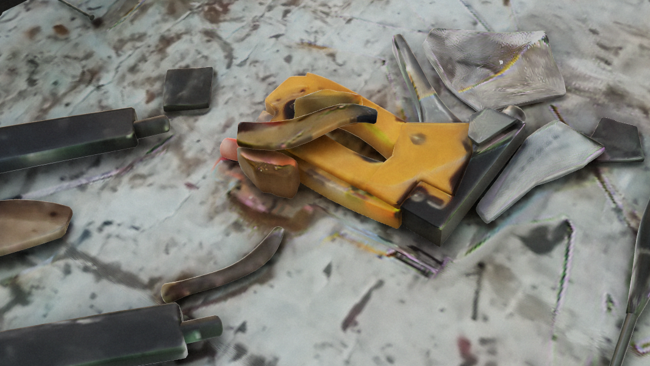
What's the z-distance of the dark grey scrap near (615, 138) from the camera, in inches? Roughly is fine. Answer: ~26 inches
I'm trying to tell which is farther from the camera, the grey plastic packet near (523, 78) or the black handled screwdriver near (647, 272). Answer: the grey plastic packet
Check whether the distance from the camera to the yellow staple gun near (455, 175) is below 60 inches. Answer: yes
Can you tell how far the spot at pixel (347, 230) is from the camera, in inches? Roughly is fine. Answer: ~25 inches
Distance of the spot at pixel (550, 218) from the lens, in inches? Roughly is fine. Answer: ~25 inches
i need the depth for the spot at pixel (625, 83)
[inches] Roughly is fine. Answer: ~27 inches
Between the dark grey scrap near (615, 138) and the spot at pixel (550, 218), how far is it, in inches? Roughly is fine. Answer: ~3 inches
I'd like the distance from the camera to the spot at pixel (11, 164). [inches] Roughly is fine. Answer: ~26 inches
